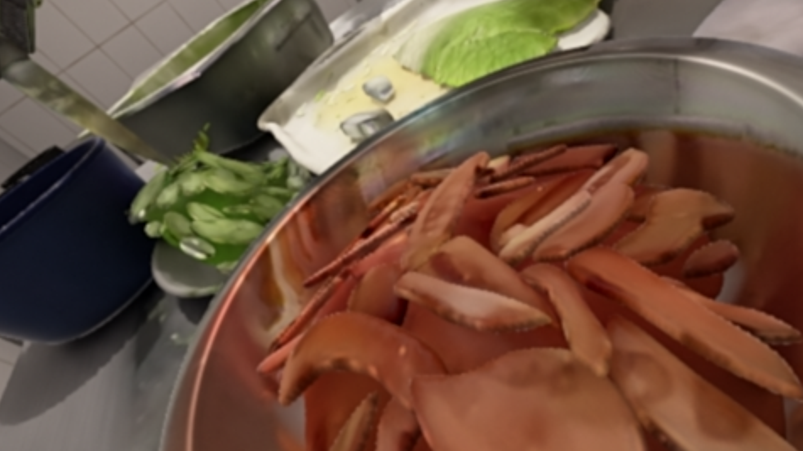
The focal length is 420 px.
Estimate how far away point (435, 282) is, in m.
0.132
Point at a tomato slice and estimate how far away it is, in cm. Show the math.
Location: (661, 311)
Edges: (576, 254), (802, 387)
Span in the image = √((802 − 576)² + (387 − 254)²) = 262 px
True span ≈ 6.2 cm
Depth = focal length × true span / span in the image = 420 × 6.2 / 262 = 9.9 cm
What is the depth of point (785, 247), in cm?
12.5
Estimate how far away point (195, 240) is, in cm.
25.9
